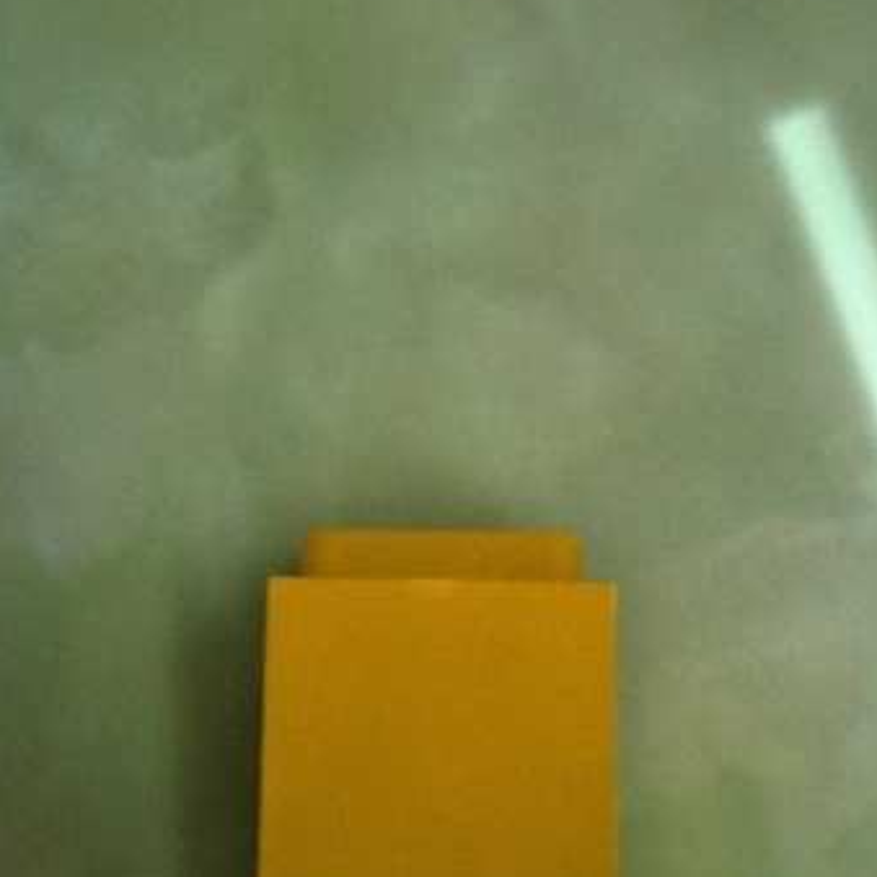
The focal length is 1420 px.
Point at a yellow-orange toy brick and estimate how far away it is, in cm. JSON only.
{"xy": [482, 733], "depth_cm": 12.6}
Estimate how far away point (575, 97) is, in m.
0.168
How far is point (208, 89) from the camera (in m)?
0.171
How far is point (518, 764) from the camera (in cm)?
12.5
